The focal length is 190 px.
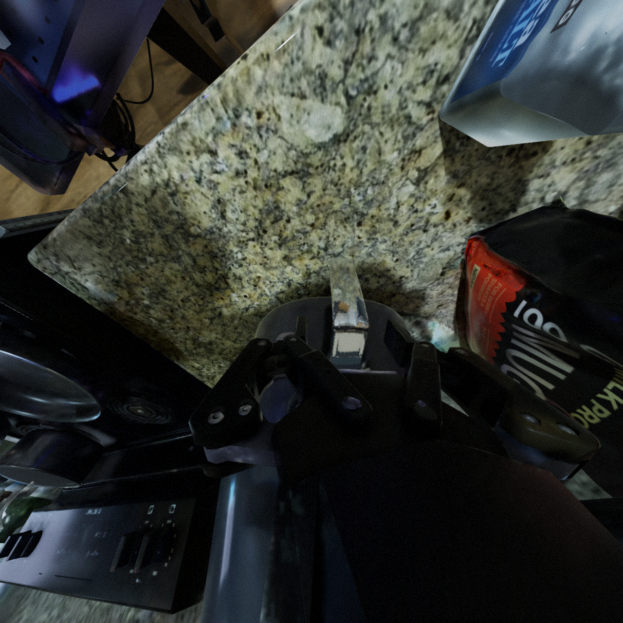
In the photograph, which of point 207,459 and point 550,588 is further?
point 207,459

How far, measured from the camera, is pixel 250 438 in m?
0.068

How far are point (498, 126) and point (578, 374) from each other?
25.6 centimetres

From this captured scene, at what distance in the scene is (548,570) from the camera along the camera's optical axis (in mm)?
24

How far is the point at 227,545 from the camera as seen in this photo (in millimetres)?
123

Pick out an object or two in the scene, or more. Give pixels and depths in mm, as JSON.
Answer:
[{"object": "dark saucepan", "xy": [52, 451], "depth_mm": 540}]

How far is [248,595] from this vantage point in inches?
3.98

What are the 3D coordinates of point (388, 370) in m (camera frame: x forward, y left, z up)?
(0.192, -0.078, -0.060)

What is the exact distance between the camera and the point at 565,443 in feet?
0.209

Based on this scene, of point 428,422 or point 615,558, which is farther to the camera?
point 428,422

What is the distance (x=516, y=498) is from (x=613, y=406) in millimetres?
305

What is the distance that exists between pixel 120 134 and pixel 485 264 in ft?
2.029

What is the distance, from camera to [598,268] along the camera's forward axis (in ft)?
0.540

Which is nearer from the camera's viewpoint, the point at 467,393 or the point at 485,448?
the point at 485,448

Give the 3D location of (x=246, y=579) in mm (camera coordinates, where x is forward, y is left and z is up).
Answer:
(105, 37, -150)

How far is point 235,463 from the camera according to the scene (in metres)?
0.071

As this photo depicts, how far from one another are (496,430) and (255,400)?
0.097m

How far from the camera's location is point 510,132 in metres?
0.162
